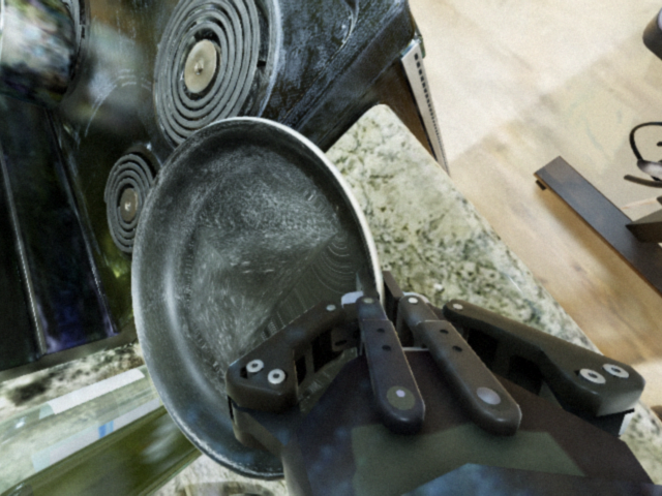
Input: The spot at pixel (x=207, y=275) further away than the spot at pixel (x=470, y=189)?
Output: no
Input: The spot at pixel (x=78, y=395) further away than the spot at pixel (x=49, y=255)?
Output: no
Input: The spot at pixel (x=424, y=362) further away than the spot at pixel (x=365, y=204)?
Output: no
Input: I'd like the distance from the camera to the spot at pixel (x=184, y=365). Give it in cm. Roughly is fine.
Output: around 26 cm
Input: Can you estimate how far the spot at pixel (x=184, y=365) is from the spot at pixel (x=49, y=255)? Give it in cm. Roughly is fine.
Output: around 36 cm
